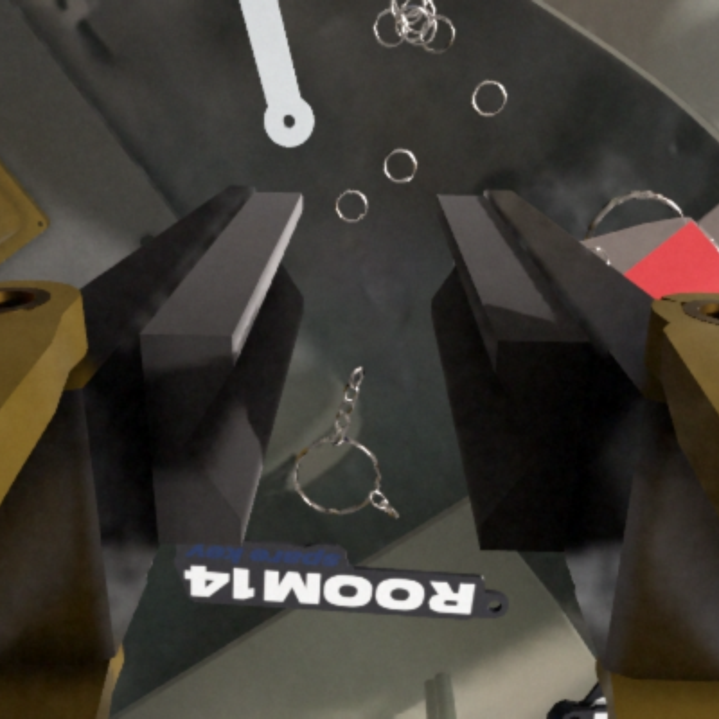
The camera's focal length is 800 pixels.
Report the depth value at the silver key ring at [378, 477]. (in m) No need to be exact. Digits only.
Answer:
0.22
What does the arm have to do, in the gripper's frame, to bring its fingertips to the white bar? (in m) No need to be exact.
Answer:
left: 0.02, up: 0.03 and forward: 0.07
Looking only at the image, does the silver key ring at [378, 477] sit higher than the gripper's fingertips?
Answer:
no
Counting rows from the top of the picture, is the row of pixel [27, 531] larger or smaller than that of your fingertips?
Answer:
larger
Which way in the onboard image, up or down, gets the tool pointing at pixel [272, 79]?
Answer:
up
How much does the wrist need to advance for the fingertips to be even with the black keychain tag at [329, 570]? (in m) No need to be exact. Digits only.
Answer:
0.07
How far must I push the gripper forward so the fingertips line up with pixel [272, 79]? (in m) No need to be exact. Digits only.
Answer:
0.07
